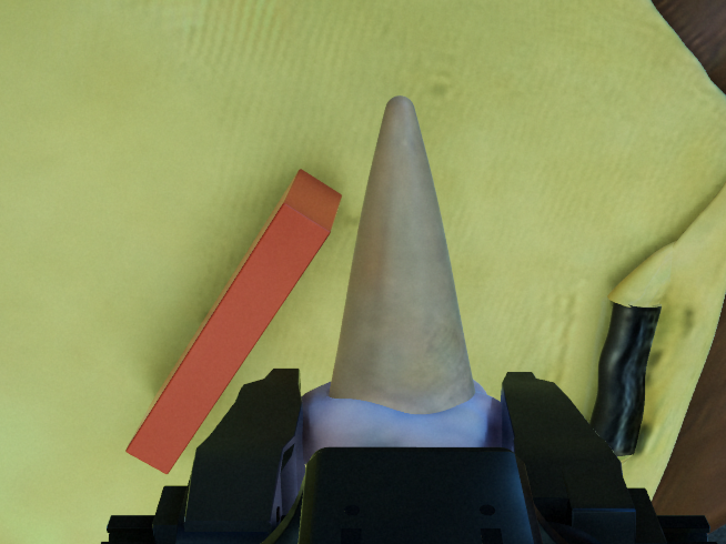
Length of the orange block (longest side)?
Roughly 91 mm.
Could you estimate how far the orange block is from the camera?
Roughly 241 mm.
